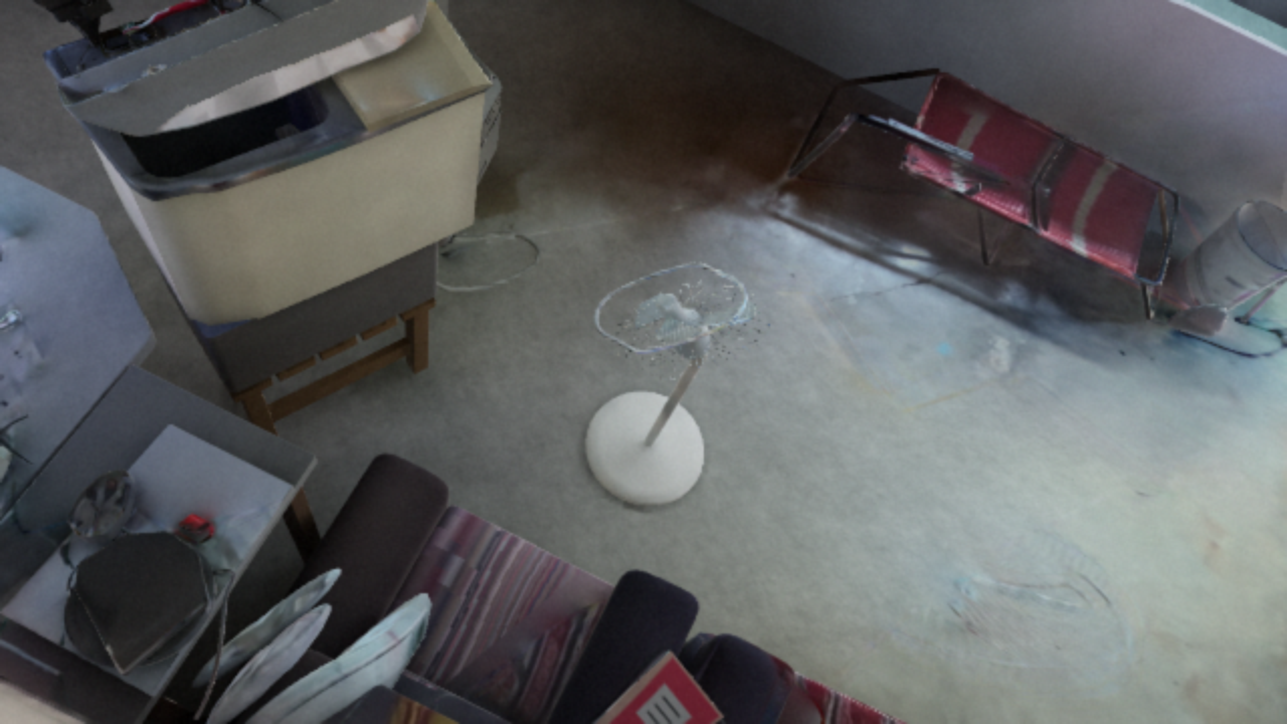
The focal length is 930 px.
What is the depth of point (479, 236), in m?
3.097
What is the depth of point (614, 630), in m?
2.101
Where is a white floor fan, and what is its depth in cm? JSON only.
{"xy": [662, 461], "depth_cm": 285.0}
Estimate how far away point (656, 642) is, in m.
2.101
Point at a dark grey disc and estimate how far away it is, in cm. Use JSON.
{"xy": [85, 646], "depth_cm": 158.0}
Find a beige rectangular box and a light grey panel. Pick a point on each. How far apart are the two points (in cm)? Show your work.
Beige rectangular box: at (373, 91), depth ~ 174.3 cm
Light grey panel: at (242, 49), depth ~ 161.8 cm
Difference across the image ~ 19.6 cm
Depth difference = 174.3 - 161.8 = 12.5 cm
Straight-line distance = sqrt(difference across the image**2 + depth difference**2) = sqrt(19.6**2 + 12.5**2) = 23.2 cm
